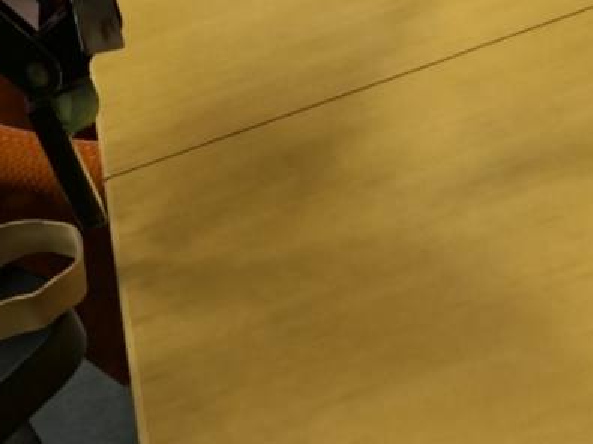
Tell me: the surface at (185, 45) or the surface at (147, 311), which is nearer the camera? The surface at (147, 311)
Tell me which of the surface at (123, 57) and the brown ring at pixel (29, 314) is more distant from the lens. The surface at (123, 57)
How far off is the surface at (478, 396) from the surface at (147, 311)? About 4.0 inches
